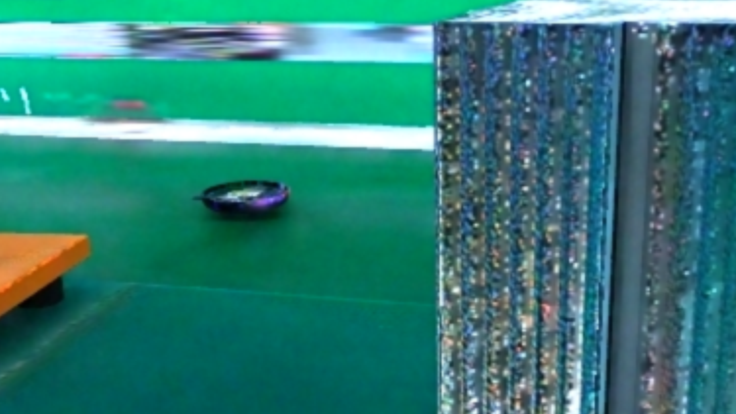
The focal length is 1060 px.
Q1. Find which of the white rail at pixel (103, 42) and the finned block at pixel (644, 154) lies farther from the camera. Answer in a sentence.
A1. The white rail sits farther back.

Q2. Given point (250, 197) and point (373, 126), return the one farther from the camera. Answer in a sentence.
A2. Point (373, 126) is further.

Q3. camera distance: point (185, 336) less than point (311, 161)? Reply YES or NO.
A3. YES.

